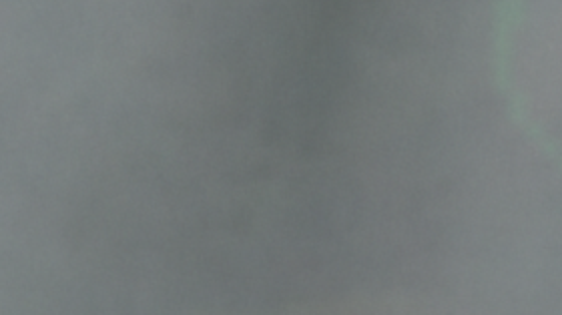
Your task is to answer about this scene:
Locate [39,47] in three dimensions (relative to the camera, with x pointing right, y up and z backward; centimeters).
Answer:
(-2.5, 1.1, -14.1)

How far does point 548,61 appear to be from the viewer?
0.139 metres

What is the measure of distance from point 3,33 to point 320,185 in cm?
3.7

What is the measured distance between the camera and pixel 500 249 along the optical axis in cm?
14.9

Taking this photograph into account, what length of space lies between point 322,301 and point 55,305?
0.099 ft

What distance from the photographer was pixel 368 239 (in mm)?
149

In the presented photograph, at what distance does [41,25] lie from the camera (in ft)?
0.460

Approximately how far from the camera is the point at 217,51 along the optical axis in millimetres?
141

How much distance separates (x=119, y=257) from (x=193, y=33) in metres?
0.028

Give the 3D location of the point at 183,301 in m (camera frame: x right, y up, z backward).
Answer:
(-0.011, -0.016, -0.153)

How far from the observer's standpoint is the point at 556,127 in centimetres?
14.2

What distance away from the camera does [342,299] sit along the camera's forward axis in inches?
5.98

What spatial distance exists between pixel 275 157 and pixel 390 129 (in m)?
0.013

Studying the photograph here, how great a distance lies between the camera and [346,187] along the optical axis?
0.480 ft

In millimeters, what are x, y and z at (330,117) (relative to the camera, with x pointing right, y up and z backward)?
(5, 4, -143)

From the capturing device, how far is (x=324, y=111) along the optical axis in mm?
143
